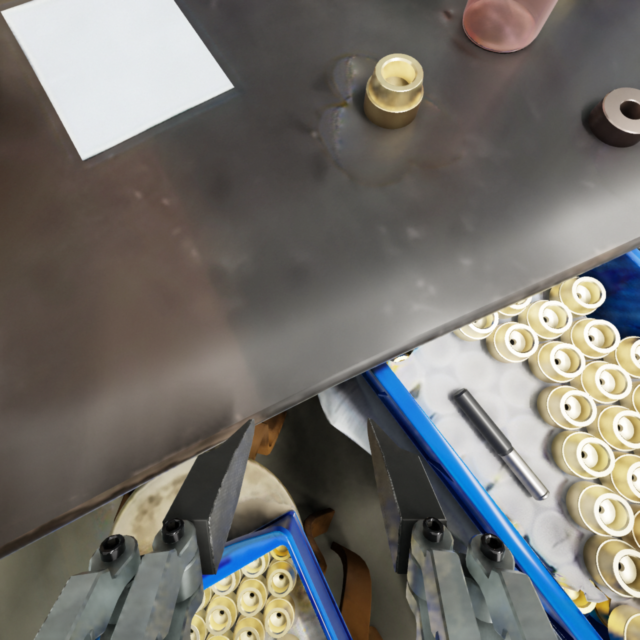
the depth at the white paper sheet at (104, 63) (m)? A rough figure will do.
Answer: Its depth is about 0.25 meters.
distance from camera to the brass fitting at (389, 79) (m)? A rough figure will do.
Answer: Maybe 0.23 meters.
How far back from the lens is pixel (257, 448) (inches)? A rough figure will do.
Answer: About 21 inches from the camera.
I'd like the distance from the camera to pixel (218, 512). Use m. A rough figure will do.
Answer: Close to 0.09 meters.
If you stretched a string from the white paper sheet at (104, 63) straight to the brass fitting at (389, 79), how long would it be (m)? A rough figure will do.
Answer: 0.22 meters or so.
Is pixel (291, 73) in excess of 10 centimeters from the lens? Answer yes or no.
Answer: yes
